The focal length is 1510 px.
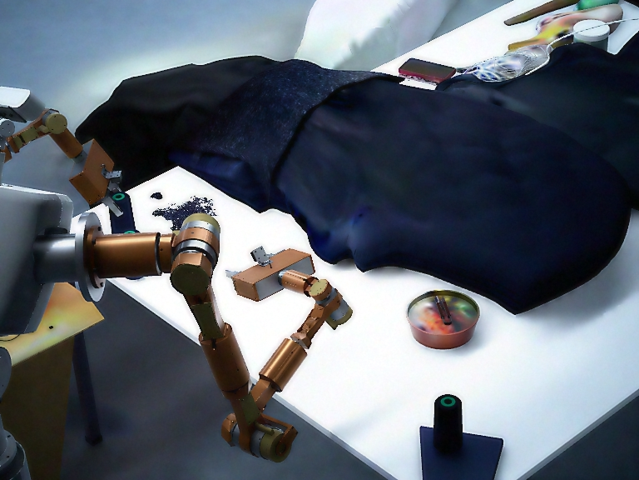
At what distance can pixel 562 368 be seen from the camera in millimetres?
3254

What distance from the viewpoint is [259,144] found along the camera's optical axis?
12.171ft

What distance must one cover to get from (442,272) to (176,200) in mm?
775

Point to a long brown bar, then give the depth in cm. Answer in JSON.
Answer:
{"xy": [527, 16], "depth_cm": 458.9}

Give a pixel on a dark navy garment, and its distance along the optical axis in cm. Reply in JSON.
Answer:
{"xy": [260, 132], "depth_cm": 372.0}

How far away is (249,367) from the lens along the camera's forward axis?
3.310 meters

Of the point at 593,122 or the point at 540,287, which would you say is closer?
the point at 540,287

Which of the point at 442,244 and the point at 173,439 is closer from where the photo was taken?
the point at 442,244

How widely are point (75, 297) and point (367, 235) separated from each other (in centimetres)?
78.3

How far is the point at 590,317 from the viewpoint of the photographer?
339.2 centimetres

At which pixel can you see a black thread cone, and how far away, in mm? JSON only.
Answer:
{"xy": [445, 410], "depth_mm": 2961}

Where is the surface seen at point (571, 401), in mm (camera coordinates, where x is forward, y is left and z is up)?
(3167, -528, -338)

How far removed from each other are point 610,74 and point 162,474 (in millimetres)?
1619

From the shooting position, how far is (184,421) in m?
4.226

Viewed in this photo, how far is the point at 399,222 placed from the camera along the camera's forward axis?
3494 millimetres

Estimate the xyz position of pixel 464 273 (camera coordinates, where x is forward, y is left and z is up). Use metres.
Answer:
(3.437, -0.330, -0.077)

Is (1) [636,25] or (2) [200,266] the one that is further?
(1) [636,25]

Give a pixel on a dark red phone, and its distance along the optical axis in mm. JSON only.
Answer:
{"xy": [422, 67], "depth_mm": 4323}

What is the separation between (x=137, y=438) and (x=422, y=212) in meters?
1.179

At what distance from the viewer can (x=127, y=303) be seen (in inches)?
184.48

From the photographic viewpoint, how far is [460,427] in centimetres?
299.6
